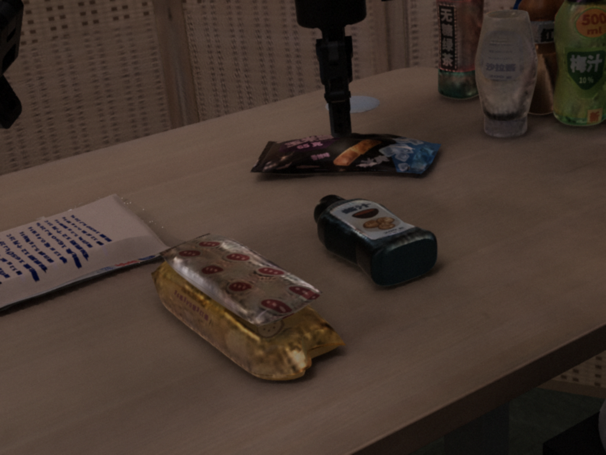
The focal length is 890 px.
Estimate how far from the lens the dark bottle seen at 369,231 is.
Roughly 75.9 centimetres
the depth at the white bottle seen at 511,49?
Roughly 100.7 centimetres
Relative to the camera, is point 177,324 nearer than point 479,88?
Yep
